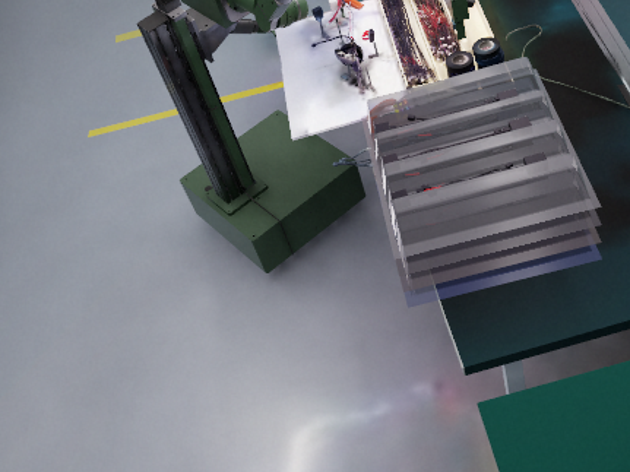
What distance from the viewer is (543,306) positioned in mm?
2076

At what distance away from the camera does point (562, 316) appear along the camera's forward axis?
6.709 feet

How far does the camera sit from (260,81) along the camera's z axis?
427.8 centimetres

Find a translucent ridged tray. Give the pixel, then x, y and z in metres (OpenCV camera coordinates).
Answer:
(404, 217), at (0.202, -0.043, 2.024)

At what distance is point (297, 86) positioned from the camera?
9.310 feet

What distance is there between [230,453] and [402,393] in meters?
0.600

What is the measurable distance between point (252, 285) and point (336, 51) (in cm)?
106.8

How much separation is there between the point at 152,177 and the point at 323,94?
1436 mm

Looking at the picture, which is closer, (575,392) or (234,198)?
(575,392)

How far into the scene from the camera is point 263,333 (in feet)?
10.703

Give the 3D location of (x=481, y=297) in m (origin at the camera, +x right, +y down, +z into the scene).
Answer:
(0.400, 0.148, 2.136)

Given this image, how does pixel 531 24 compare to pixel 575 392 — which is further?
pixel 531 24

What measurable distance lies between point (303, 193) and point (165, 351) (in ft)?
2.523

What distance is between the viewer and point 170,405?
3155 millimetres

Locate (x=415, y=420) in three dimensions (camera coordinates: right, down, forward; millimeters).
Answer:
(325, 593, 2875)

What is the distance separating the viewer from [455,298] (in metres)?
2.153

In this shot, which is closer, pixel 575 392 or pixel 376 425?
pixel 575 392

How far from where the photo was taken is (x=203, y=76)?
9.790ft
